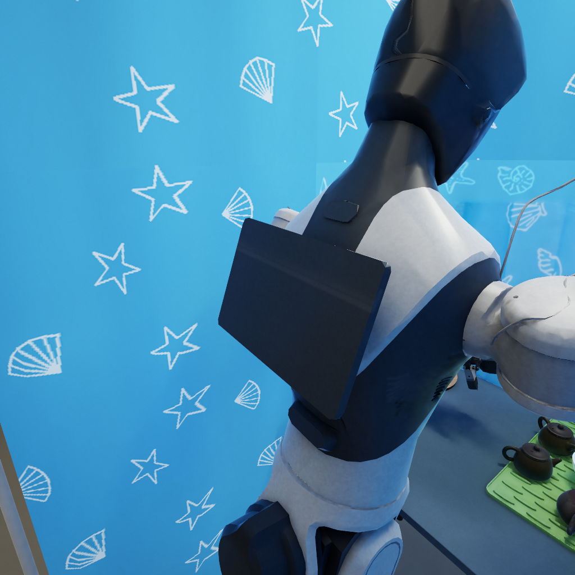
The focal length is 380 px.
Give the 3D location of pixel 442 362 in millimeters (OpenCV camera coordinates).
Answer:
(188, 91, 458)

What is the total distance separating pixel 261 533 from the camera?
55.9 cm

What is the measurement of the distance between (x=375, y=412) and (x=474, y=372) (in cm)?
53.2

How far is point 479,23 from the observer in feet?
1.407

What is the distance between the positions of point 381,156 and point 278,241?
0.169 m

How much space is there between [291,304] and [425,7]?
378mm

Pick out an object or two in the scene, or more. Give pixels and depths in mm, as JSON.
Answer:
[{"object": "dark teapot", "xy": [524, 464], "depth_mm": 837}]

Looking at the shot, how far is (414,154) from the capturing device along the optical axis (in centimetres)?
46.6

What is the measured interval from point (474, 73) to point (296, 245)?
288mm

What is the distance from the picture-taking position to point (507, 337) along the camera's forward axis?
0.389 meters

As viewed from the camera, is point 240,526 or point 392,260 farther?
point 240,526

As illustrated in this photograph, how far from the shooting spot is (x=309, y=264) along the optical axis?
1.445 feet

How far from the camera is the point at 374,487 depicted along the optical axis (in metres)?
0.558

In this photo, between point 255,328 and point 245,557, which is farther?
point 245,557

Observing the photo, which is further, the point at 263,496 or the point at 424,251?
the point at 263,496

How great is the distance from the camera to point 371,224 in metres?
0.449

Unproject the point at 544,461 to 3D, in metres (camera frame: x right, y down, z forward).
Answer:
(0.562, 0.380, 0.822)

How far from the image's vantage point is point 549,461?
826mm
